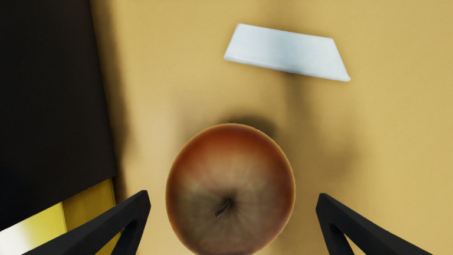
Can you tell me the distance from the gripper's fingers to the white slanted slab? [mm] Use a full sentence. Answer: Measured at the fingertips, my distance to the white slanted slab is 119 mm.
Can you tell me the distance from the gripper's fingers to the spot at pixel (x=82, y=193)? [mm] Use a full sentence. Answer: Measured at the fingertips, my distance to the spot at pixel (x=82, y=193) is 108 mm.
Can you tell me the distance from the gripper's fingers to the spot at pixel (x=92, y=216)? [mm] Use a full sentence. Answer: Measured at the fingertips, my distance to the spot at pixel (x=92, y=216) is 110 mm.
